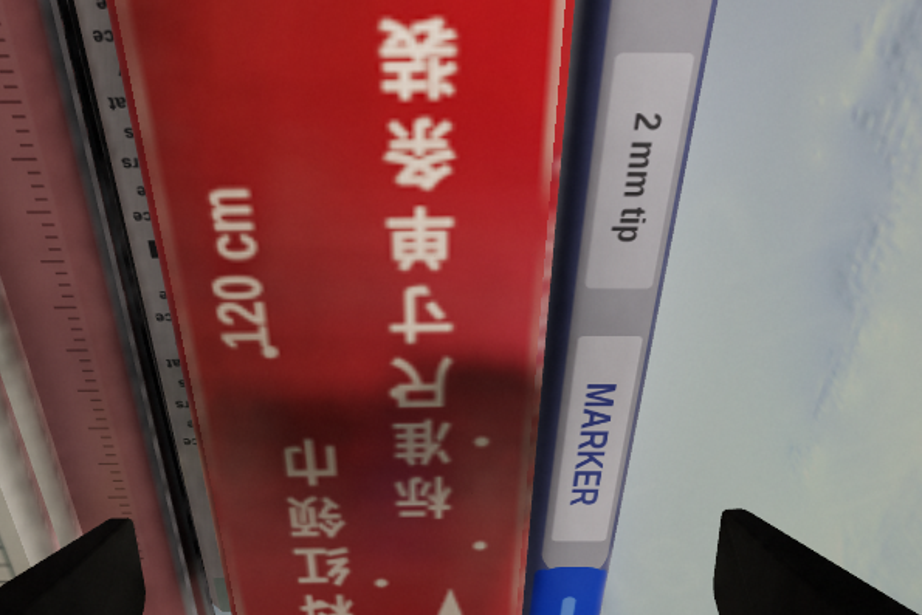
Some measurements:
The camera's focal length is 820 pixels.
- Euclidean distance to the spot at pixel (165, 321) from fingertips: 2.7 inches.
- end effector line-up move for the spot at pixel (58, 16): 2.3 inches to the left, 2.6 inches up.
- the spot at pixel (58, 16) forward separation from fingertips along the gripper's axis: 1.7 inches.
